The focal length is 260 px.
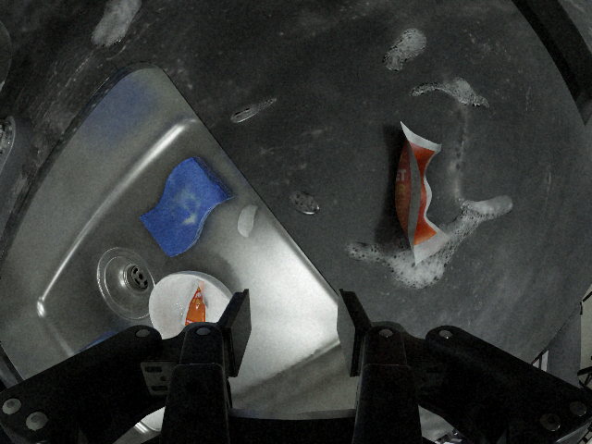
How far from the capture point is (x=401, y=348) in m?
0.063

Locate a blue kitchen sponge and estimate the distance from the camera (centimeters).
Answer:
(179, 212), 29.4 centimeters

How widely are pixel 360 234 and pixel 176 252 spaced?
23.3cm

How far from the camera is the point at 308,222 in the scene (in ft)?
0.548

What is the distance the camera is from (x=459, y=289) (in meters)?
0.173

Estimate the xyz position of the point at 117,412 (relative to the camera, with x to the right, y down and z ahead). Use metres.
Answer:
(-0.050, 0.054, 0.049)

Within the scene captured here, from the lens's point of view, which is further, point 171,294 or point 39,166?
point 171,294

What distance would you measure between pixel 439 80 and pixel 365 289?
0.162 metres

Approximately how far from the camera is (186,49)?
153 mm

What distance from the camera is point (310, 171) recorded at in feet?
0.536

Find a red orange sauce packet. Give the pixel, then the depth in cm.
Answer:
[423, 152], 15.5 cm

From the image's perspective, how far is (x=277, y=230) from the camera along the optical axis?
31.5 cm

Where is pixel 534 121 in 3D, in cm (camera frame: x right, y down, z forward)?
(21.3, -9.0, 15.5)

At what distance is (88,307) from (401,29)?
1.819 ft

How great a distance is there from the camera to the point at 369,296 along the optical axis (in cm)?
17.3

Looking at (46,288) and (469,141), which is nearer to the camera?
(469,141)

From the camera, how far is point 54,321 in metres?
0.338

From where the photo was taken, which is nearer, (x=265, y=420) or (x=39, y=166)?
(x=265, y=420)

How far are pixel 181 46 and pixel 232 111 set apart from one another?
0.072m
